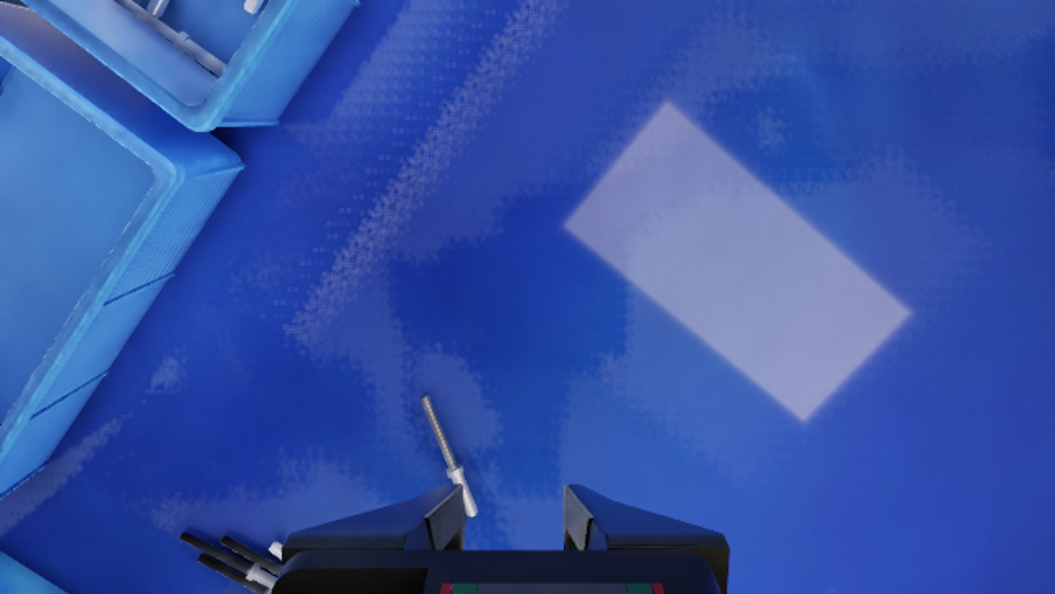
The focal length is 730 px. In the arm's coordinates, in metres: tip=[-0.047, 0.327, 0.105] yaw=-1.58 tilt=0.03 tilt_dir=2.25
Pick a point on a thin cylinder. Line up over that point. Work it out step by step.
Thin cylinder: pixel (262, 579)
Spot straight below the gripper: (521, 416)
Error right in the picture: about -0.096 m
Error up in the picture: about -0.064 m
Picture right, in the arm's axes = (cos(yaw), sin(yaw)) = (cos(-1.58), sin(-1.58)) = (-0.009, -1.000)
Picture up, in the arm's axes = (-sin(yaw), cos(yaw)) = (1.000, -0.009)
Move = error right * picture right + error up * picture up = -0.096 * (-0.009, -1.000) + (-0.064) * (1.000, -0.009) = (-0.063, 0.097) m
Goal = tip + move = (-0.047, 0.327) + (-0.063, 0.097) = (-0.110, 0.424) m
Length of the move = sqrt((-0.063)^2 + 0.097^2) = 0.116 m
Lined up before moving (within 0.02 m)? 0.116 >= 0.02, so no
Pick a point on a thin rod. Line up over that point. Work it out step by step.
Thin rod: pixel (160, 27)
Spot straight below the gripper: (521, 416)
Error right in the picture: about -0.109 m
Error up in the picture: about 0.129 m
Picture right, in the arm's axes = (cos(yaw), sin(yaw)) = (cos(-1.58), sin(-1.58)) = (-0.009, -1.000)
Picture up, in the arm's axes = (-sin(yaw), cos(yaw)) = (1.000, -0.009)
Move = error right * picture right + error up * picture up = -0.109 * (-0.009, -1.000) + 0.129 * (1.000, -0.009) = (0.130, 0.108) m
Goal = tip + move = (-0.047, 0.327) + (0.130, 0.108) = (0.083, 0.435) m
Length of the move = sqrt(0.130^2 + 0.108^2) = 0.169 m
Lined up before moving (within 0.02 m)? 0.169 >= 0.02, so no
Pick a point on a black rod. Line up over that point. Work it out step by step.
Black rod: pixel (239, 550)
Spot straight below the gripper: (521, 416)
Error right in the picture: about -0.105 m
Error up in the picture: about -0.053 m
Picture right, in the arm's axes = (cos(yaw), sin(yaw)) = (cos(-1.58), sin(-1.58)) = (-0.009, -1.000)
Picture up, in the arm's axes = (-sin(yaw), cos(yaw)) = (1.000, -0.009)
Move = error right * picture right + error up * picture up = -0.105 * (-0.009, -1.000) + (-0.053) * (1.000, -0.009) = (-0.052, 0.105) m
Goal = tip + move = (-0.047, 0.327) + (-0.052, 0.105) = (-0.099, 0.432) m
Length of the move = sqrt((-0.052)^2 + 0.105^2) = 0.117 m
Lined up before moving (within 0.02 m)? 0.117 >= 0.02, so no
